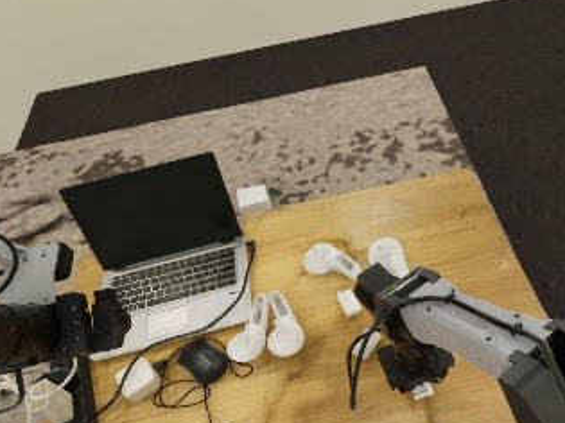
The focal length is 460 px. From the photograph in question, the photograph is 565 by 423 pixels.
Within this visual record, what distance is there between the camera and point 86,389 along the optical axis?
35.02 inches

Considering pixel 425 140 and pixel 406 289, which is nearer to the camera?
pixel 406 289

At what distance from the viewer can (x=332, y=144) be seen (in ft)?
5.031

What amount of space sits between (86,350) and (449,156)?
1.157 m

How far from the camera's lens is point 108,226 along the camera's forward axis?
1037 mm

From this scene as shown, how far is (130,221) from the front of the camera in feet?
3.386

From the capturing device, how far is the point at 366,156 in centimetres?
145.5

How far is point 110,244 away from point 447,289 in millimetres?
792

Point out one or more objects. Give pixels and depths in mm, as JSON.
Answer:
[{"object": "white charger block", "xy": [139, 380], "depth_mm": 863}, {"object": "black power strip", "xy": [85, 393], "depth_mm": 879}, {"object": "laptop", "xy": [139, 221], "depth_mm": 1032}, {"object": "white controller", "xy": [329, 255], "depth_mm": 931}, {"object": "black computer mouse", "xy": [210, 370], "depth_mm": 848}]

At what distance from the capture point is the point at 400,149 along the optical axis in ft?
4.723

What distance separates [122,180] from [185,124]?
83.0 cm

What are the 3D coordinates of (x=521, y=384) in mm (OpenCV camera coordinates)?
(169, 122, 294)

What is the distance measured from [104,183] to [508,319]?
32.88 inches

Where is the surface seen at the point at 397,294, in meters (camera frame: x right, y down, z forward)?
(0.133, 0.096, 0.510)

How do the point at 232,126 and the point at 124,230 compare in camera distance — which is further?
the point at 232,126

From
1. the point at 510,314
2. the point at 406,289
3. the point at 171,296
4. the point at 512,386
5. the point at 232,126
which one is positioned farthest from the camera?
the point at 232,126

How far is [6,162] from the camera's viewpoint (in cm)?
187.1

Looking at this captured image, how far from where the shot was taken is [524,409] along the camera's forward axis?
29.6 cm
